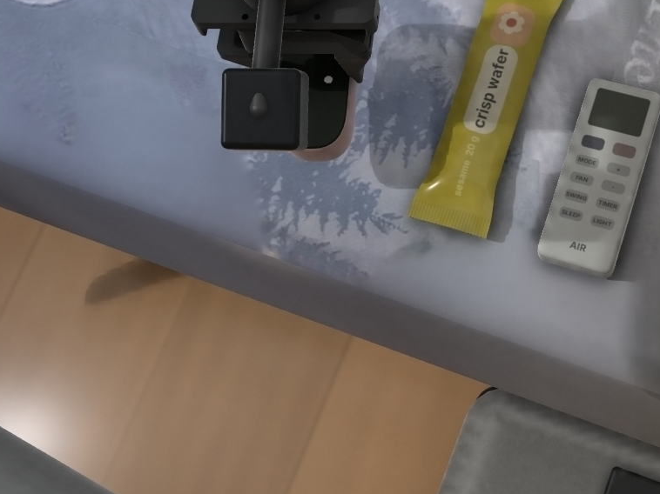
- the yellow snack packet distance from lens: 79.6 cm
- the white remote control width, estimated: 4.8 cm
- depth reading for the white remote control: 75.5 cm
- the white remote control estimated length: 12.2 cm
